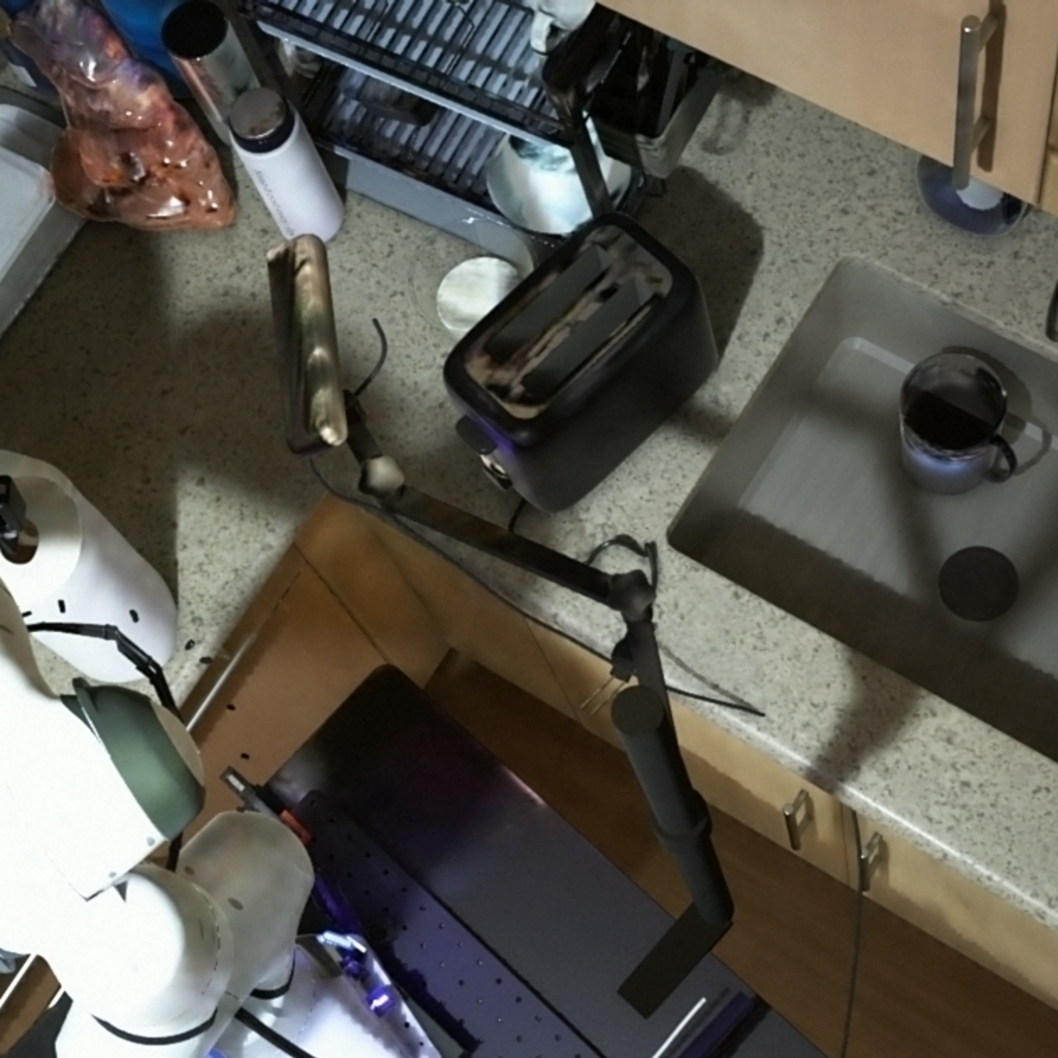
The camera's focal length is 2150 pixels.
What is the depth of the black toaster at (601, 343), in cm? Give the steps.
True size ≈ 26.3 cm
Edge pixels: (480, 456), (686, 265)
Size in pixels = sqrt((686 - 480)^2 + (456 - 265)^2) = 281 px
Depth = focal length * true size / size in pixels = 2150 * 26.3 / 281 = 201.2 cm
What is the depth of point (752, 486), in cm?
235.6
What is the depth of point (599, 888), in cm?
203.7
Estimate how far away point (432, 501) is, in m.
1.700
